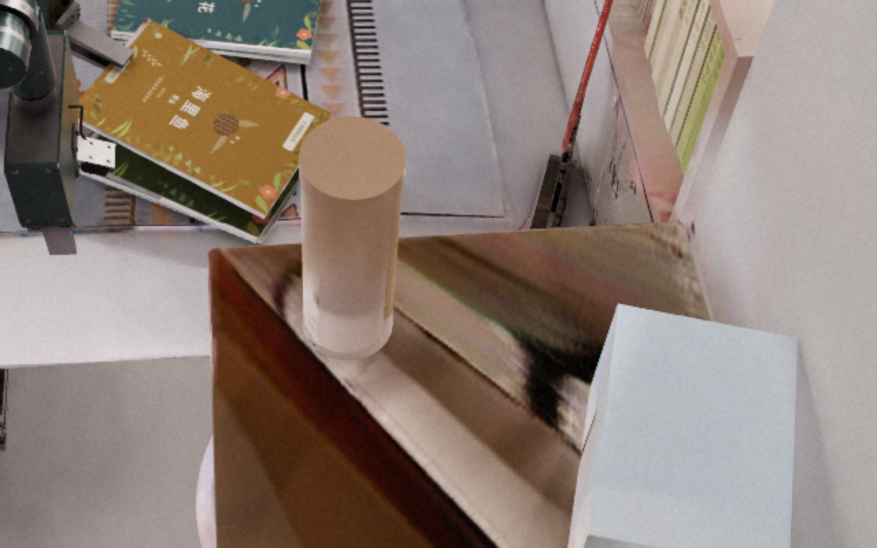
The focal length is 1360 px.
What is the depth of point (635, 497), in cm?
88.8
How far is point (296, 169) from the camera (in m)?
1.45
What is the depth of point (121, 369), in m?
2.16
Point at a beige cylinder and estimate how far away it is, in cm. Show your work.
Position in the image: (347, 217)
Opposite edges: (301, 238), (398, 238)
Apparent span = 398 - 301 = 97 px
True span ≈ 7.0 cm
Depth = focal length × true span / apparent span = 1360 × 7.0 / 97 = 98.1 cm
